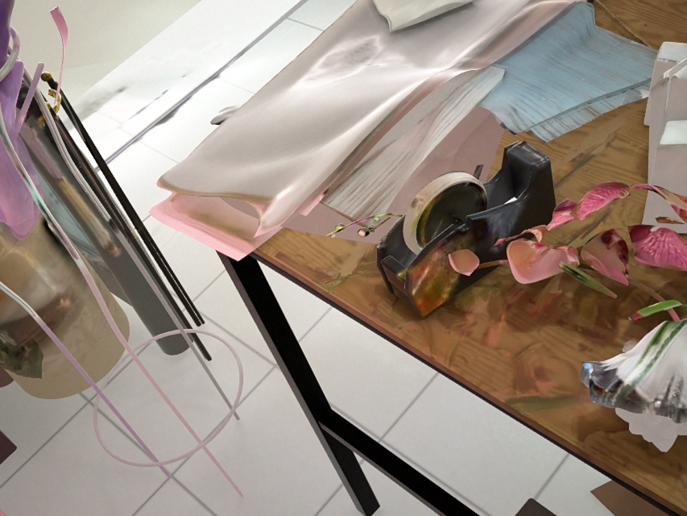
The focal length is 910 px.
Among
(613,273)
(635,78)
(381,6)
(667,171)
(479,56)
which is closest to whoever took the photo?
(613,273)

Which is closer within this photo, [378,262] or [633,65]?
[378,262]

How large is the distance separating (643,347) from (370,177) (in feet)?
1.18

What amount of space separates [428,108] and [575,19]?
0.708 feet

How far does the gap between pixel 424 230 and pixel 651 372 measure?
243 mm

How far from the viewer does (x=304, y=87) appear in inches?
43.04

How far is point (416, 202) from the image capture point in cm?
80.6

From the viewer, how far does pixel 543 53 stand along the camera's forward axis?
102.8cm

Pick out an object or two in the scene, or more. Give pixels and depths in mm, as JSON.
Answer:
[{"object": "white flower", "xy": [668, 385], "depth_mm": 657}, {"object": "pink orchid spray", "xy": [606, 259], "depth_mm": 769}, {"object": "wrapping sheet", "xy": [307, 107], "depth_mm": 1034}]

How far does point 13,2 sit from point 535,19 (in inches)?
23.36

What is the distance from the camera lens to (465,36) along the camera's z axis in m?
1.05

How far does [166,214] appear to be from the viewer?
1.04 m

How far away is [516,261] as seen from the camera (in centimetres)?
78.9

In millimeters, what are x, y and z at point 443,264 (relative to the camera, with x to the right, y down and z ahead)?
(91, 6, 829)

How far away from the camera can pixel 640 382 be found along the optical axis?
26.16 inches

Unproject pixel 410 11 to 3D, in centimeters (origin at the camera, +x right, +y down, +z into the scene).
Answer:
(8.3, -30.5, 112.4)

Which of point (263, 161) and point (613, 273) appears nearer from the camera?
point (613, 273)

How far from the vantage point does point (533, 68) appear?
1.01 meters
